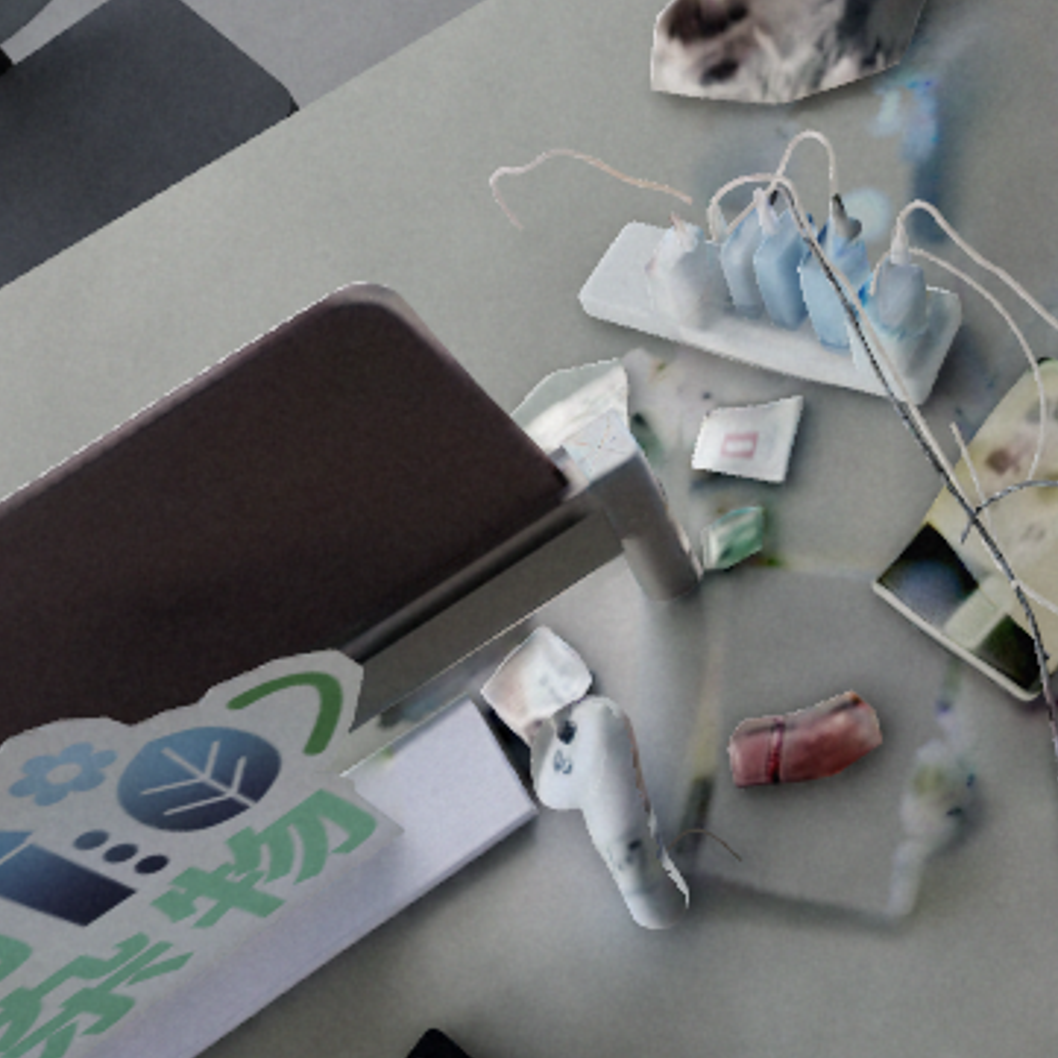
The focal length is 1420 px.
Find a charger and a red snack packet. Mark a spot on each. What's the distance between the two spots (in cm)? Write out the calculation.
Charger: at (901, 309), depth ≈ 82.1 cm
Red snack packet: at (819, 742), depth ≈ 76.9 cm
Offset across the image ≈ 24.8 cm
Depth offset = 82.1 − 76.9 = 5.2 cm
Total distance = √(offset across the image² + depth offset²) = √(24.8² + 5.2²) = 25.3 cm
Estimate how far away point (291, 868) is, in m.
0.759
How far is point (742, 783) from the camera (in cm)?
77.0
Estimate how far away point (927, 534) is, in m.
0.825
